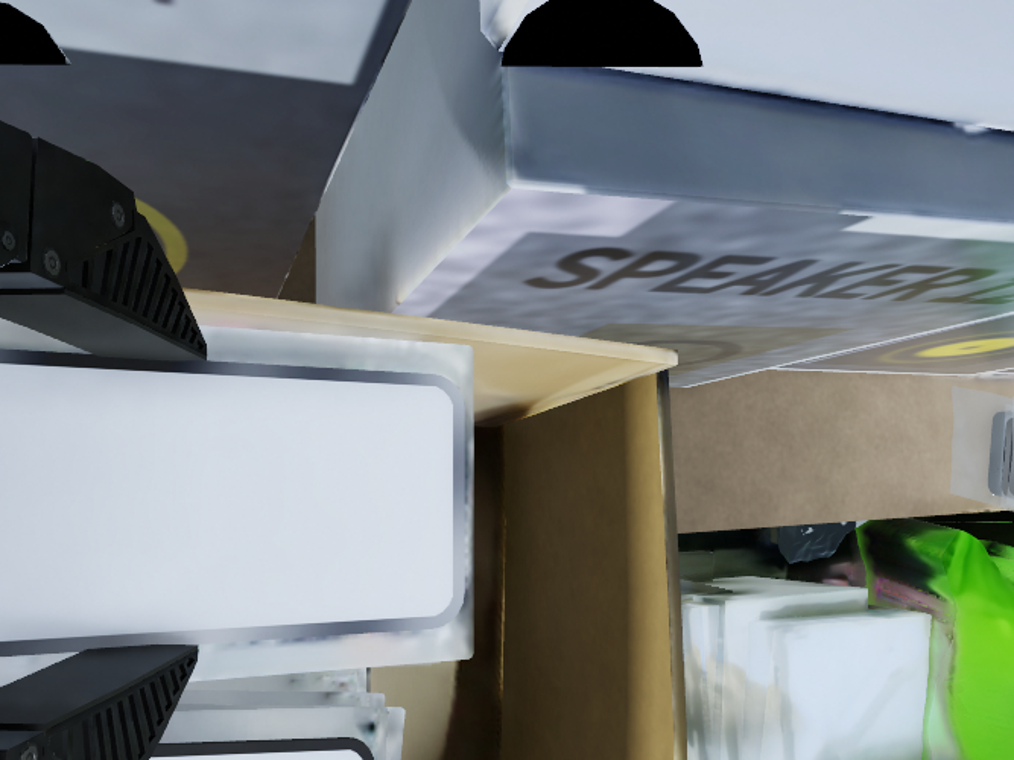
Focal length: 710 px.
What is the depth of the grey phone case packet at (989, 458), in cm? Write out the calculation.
Physical size ≈ 10.3 cm
Opposite edges: (989, 504), (991, 393)
Size in the image = √((991 - 989)² + (504 - 393)²) = 111 px
Depth = focal length × physical size / size in the image = 710 × 10.3 / 111 = 65.9 cm
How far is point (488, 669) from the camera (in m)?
0.44
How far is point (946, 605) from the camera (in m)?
0.95
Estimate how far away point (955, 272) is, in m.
0.25
